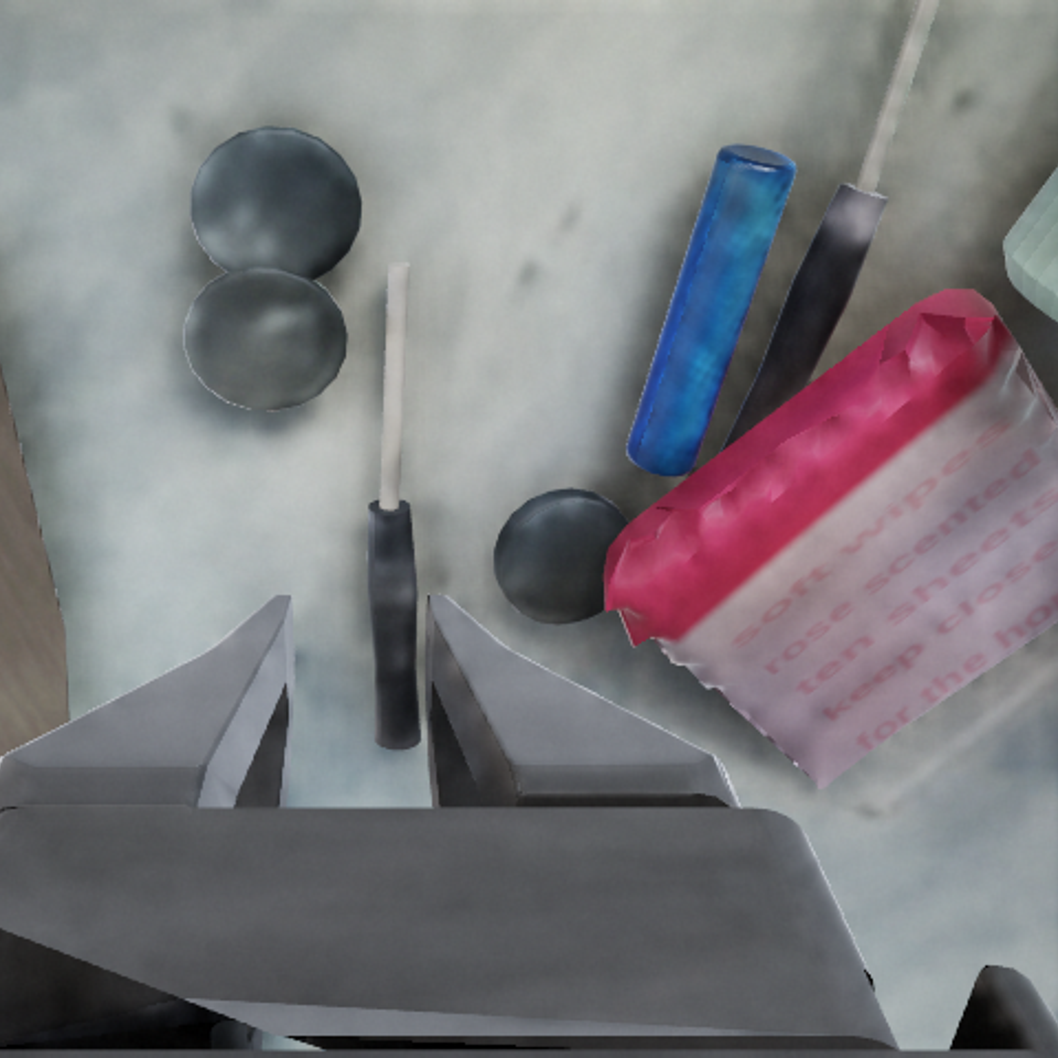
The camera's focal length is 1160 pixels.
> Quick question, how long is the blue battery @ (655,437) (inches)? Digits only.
1.7
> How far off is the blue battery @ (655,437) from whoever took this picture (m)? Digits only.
0.157
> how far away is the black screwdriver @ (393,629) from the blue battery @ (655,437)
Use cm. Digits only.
4.9
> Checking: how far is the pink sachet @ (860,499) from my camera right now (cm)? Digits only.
15.3
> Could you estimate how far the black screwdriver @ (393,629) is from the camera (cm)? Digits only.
17.7
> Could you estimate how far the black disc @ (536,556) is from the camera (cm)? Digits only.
17.3
